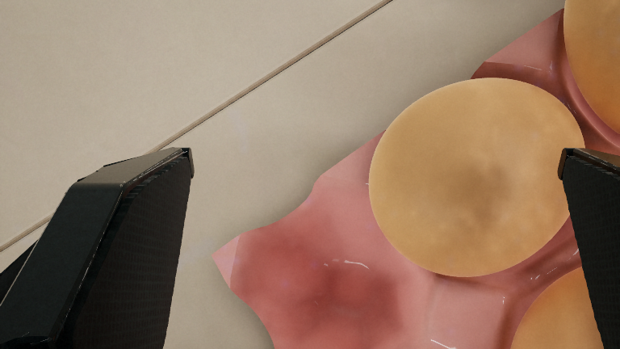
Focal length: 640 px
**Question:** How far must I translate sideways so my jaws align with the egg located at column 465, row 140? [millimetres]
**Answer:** right by 18 millimetres

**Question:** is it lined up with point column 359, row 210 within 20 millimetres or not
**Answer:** no

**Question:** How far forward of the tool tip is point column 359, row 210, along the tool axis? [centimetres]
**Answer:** 4.1 centimetres

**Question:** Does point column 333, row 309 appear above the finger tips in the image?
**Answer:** no

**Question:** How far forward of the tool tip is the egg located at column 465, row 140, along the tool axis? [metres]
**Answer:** 0.013 metres

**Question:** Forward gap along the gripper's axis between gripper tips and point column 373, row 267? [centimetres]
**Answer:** 4.6 centimetres

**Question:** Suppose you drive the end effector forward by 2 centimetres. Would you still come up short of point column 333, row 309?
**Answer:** yes

